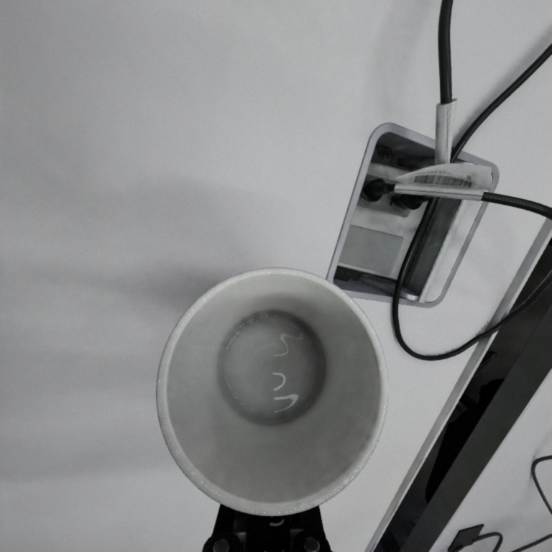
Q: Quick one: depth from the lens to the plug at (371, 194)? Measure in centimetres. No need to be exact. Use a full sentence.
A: The range from the camera to the plug at (371, 194) is 25 centimetres.
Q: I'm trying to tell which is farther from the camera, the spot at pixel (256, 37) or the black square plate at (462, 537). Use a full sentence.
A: Comparing how far the spot at pixel (256, 37) and the black square plate at (462, 537) are from the camera, the farther is the black square plate at (462, 537).
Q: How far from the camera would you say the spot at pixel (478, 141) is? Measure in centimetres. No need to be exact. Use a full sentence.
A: The camera sees the spot at pixel (478, 141) at a depth of 23 centimetres.
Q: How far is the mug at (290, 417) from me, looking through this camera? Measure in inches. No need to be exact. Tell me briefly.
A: The mug at (290, 417) sits 6 inches from the camera.
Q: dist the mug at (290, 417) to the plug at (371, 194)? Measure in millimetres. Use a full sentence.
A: The direct distance between the mug at (290, 417) and the plug at (371, 194) works out to 218 millimetres.
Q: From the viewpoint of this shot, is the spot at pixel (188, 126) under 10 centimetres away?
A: No
